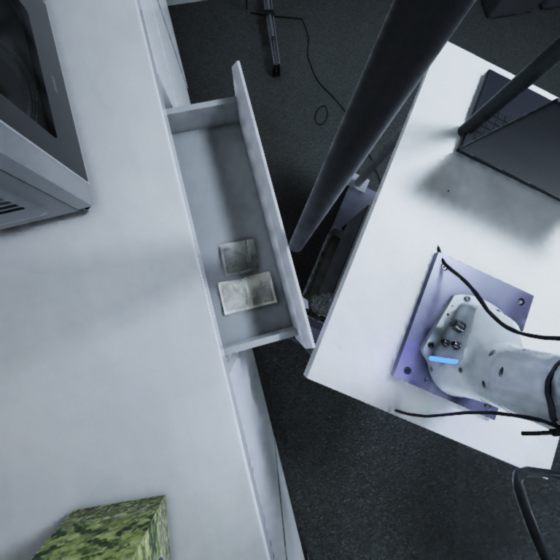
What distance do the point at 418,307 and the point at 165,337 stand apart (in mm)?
521

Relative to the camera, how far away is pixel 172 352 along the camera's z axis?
1.368ft

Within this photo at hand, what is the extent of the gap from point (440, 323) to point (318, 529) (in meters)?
1.281

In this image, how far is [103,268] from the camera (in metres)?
0.421

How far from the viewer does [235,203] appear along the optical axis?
64.2 cm

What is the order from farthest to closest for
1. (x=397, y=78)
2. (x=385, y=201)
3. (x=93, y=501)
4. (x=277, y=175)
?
(x=277, y=175)
(x=385, y=201)
(x=93, y=501)
(x=397, y=78)

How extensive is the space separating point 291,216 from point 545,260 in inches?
38.80

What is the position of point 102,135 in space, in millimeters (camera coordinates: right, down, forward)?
(-296, -241, 441)

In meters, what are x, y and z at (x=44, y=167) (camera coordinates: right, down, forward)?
(-0.286, -0.137, 0.321)

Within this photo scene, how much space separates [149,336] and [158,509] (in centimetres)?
23.8

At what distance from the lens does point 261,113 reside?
1.423 metres

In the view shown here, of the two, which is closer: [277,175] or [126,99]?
[126,99]

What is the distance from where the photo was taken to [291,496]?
49.33 inches

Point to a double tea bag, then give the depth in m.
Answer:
(236, 294), 0.614 m

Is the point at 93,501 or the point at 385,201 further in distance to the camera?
the point at 385,201

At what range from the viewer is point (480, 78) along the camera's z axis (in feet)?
2.200

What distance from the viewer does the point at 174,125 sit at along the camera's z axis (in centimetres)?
62.0

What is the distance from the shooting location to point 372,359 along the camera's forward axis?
23.06 inches
